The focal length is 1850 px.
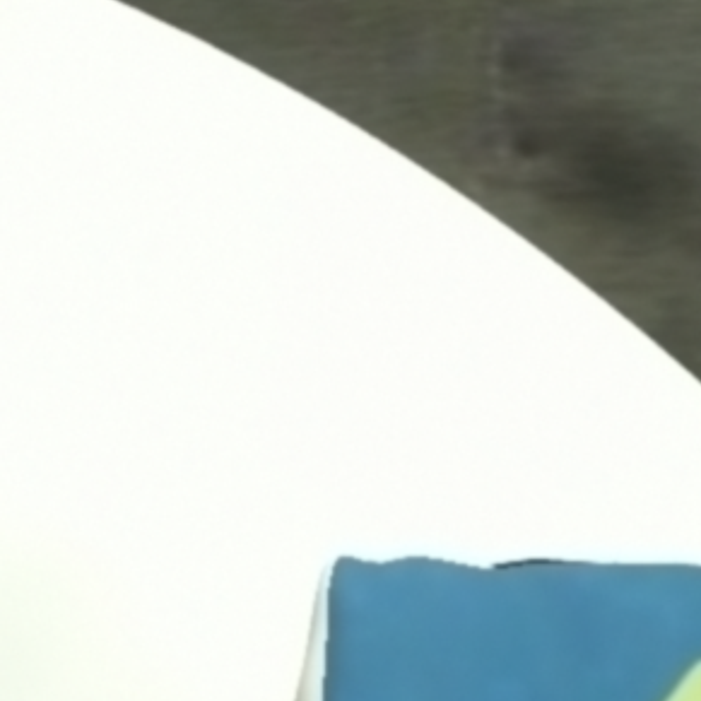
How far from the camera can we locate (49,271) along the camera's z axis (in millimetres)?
369

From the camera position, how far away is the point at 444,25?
1.73 metres

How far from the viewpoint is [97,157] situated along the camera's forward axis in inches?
15.54

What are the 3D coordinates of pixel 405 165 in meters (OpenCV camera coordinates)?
(0.012, -0.039, 0.393)

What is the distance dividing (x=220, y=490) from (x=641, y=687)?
0.14 metres

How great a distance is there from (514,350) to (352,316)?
0.105ft

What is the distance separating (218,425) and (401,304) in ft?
0.15

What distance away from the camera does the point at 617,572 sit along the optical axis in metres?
0.21

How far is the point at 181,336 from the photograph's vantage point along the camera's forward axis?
0.35m

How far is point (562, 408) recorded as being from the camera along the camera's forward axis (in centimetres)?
34.1

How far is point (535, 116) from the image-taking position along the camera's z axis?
1.63m

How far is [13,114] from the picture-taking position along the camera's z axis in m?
0.41

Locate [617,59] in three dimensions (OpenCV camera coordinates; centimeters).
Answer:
(24.3, -26.5, 169.7)

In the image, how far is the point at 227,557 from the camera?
1.036 ft

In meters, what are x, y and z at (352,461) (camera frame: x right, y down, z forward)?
(0.000, 0.020, 0.332)

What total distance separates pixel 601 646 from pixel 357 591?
0.03m
